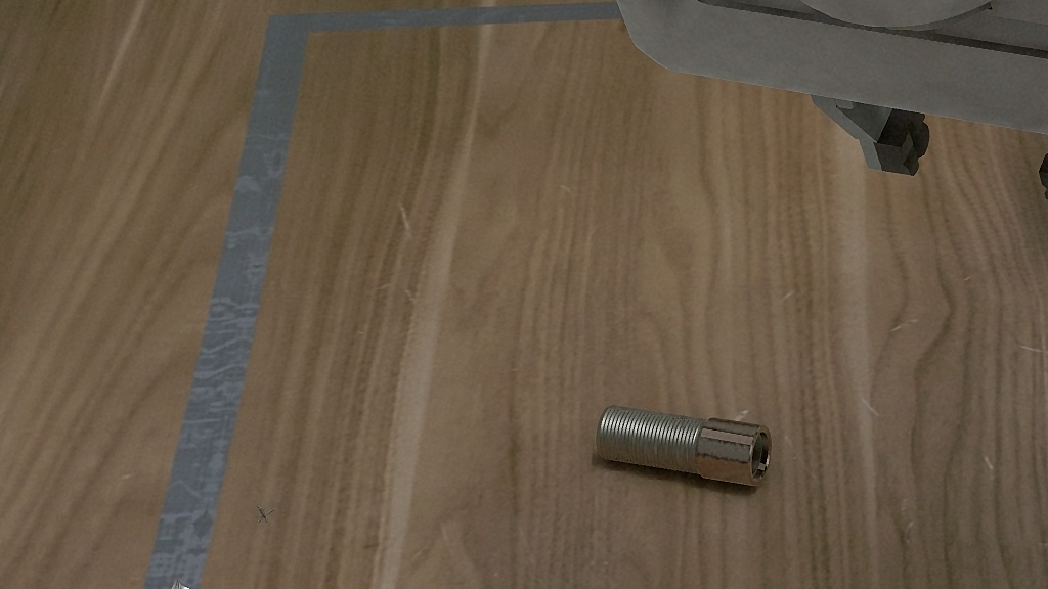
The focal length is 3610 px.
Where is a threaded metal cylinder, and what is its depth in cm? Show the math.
Pixel: (616, 431)
Edge pixels: (596, 430), (770, 457)
Size in the image = √((770 - 596)² + (457 - 430)²) = 176 px
Physical size ≈ 6.6 cm
Depth = focal length · physical size / size in the image = 3610 · 6.6 / 176 = 135.4 cm
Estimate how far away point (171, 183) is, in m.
1.595
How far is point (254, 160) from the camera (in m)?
1.608
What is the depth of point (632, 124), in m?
1.611
